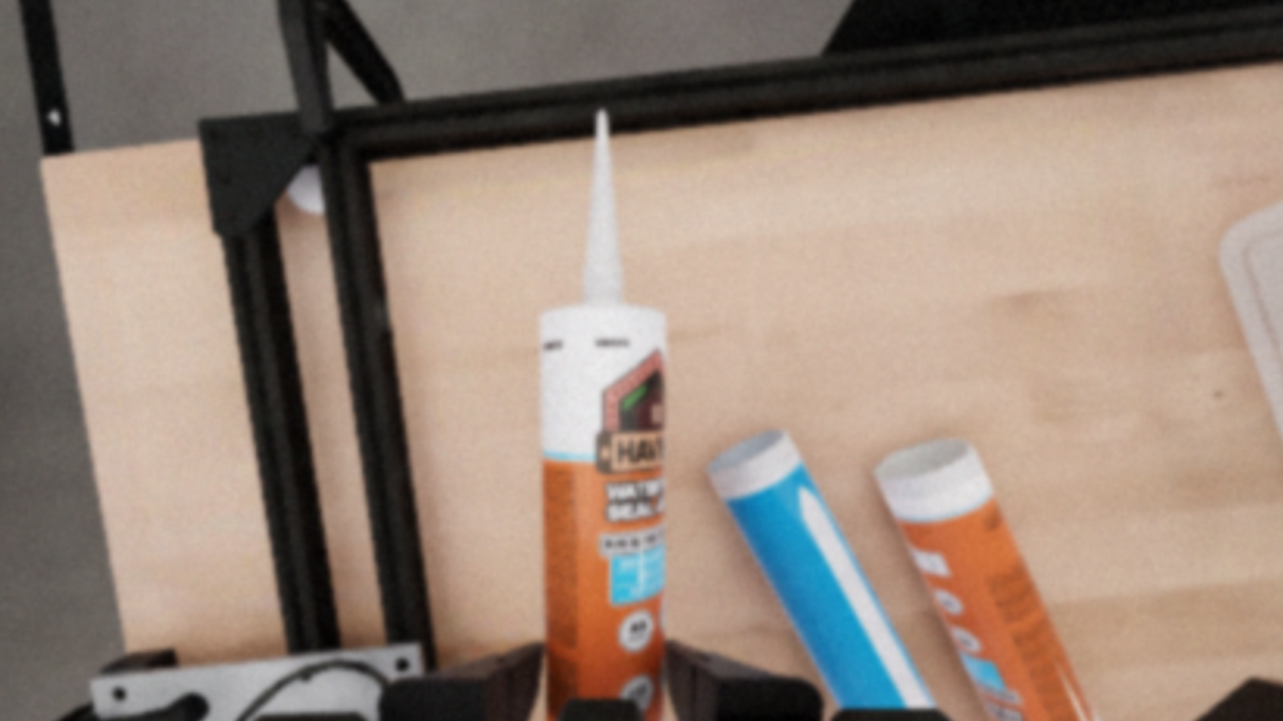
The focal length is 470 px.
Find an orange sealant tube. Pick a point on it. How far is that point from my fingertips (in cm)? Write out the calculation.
Where the fingertips would meet: pixel (605, 651), depth ≈ 20.0 cm
Orange sealant tube: pixel (591, 507), depth ≈ 16.4 cm
Ahead = object depth − fingertip depth = 16.4 − 20.0 = -3.6 cm
Right of the fingertips ≈ -0.4 cm
Down from the fingertips ≈ -6.6 cm
Total distance = √(ahead² + right² + down²) = √((-3.6)² + (-0.4)² + (-6.6)²) = 7.5 cm
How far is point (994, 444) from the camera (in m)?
0.283
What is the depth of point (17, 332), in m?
1.109
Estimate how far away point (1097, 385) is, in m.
0.281
